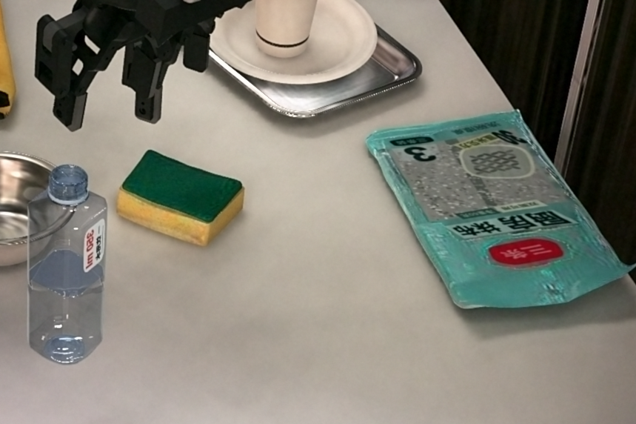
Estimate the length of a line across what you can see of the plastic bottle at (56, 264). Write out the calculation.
Physical size ~ 6.2 cm
Edges: (27, 264), (105, 264)
Size in pixels = 105 - 27 = 78 px
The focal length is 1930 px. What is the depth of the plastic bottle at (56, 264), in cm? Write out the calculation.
Depth = focal length * physical size / size in pixels = 1930 * 6.2 / 78 = 153.4 cm
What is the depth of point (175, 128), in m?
1.86
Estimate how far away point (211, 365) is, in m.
1.61
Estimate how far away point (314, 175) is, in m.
1.83
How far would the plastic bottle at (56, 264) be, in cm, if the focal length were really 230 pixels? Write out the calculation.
Depth = focal length * physical size / size in pixels = 230 * 6.2 / 78 = 18.3 cm
